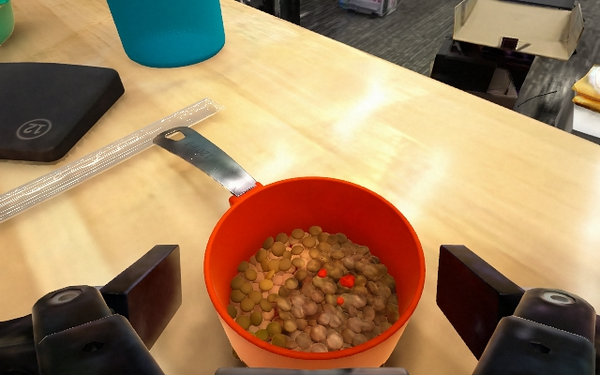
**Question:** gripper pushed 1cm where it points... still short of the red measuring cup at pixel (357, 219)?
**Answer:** yes

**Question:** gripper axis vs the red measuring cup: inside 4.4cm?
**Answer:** yes

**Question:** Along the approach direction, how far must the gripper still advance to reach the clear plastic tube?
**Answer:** The clear plastic tube: 8.0cm.

